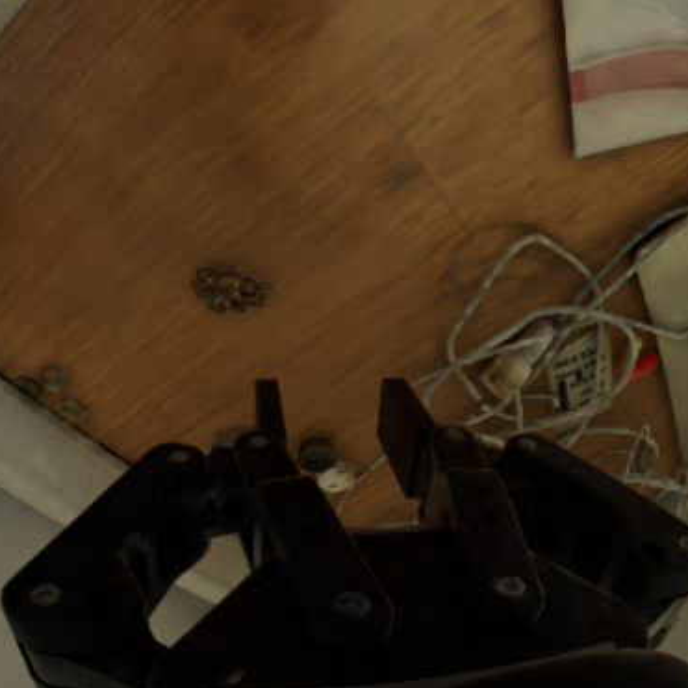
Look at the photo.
How far away does the white cloth bag at (618, 76) sit from the point where this was shot (mm)?
222
How far away does the plug at (503, 369) sit from the point where this was shot (mm)?
308
How far away does point (251, 39) sit from the point where this was shot (mm)?
202
How far away does point (599, 54) sit from the point where this was shot (mm)?
215
How far away does point (271, 653) sit from the point where this was shot (mm)?
67
